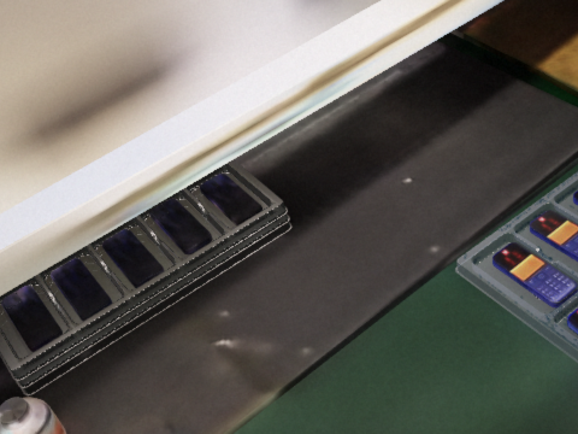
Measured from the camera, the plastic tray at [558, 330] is 1.1 m away.
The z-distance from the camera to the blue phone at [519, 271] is 1.2 m.
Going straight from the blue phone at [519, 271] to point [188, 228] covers 0.5 m.
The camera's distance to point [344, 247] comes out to 1.3 m.
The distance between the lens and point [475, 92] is 1.5 m.
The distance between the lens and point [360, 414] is 1.1 m.
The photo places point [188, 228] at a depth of 1.3 m.
